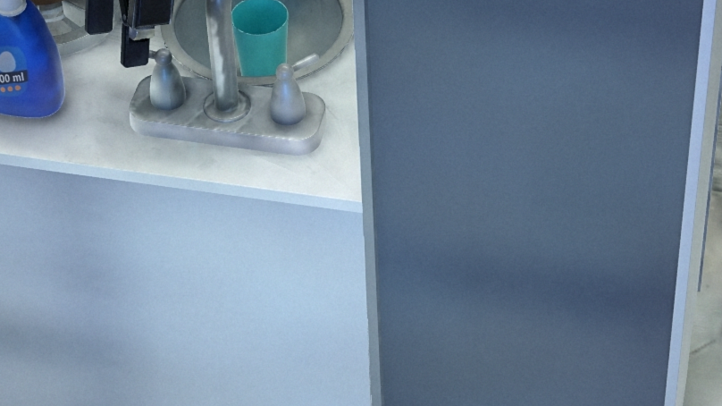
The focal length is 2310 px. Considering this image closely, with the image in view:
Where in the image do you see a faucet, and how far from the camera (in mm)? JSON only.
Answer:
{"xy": [205, 125], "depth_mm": 1838}

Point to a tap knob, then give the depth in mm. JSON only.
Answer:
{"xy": [170, 83], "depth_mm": 1835}

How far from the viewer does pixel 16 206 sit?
1.899 meters

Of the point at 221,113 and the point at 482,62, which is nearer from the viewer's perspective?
the point at 482,62

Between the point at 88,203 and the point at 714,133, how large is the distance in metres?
0.574

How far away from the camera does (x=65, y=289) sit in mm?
1964

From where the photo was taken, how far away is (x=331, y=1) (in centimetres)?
197.2

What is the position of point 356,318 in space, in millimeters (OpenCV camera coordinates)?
(-4, 96, 1911)

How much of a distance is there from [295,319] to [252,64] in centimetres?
21.9

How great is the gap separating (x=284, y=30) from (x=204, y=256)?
203 mm

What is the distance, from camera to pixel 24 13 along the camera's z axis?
180.7 centimetres

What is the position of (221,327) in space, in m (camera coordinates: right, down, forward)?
(-0.118, 0.106, 1.957)

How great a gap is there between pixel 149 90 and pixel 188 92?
0.031m

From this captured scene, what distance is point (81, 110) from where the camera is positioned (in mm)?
1877

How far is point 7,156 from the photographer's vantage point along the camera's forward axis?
1847 millimetres

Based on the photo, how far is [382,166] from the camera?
5.843ft

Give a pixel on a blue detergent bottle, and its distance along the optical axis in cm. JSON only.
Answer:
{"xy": [24, 47], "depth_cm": 181.3}

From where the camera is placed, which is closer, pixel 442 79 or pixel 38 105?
pixel 442 79

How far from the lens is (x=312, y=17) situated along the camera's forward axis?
199.6 cm

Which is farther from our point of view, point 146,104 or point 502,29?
point 146,104
